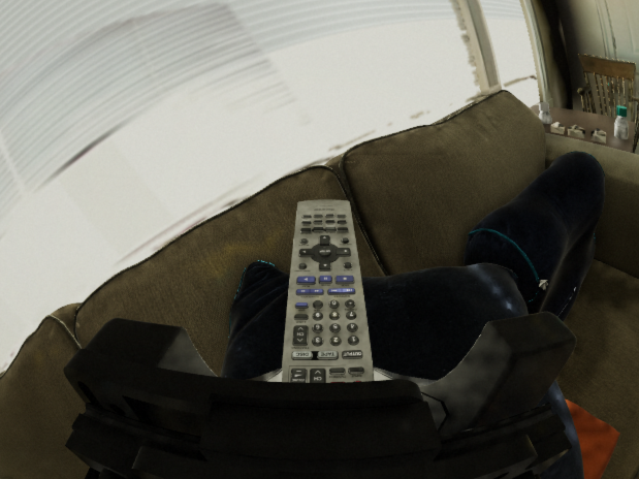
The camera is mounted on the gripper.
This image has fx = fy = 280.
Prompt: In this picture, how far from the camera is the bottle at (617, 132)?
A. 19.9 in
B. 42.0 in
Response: A. 19.9 in

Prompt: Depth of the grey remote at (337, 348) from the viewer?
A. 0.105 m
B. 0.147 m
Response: B. 0.147 m

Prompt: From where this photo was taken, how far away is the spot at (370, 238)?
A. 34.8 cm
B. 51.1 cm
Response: B. 51.1 cm

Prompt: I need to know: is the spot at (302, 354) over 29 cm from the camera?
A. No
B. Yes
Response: A. No

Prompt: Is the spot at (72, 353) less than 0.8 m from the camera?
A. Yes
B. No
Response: A. Yes

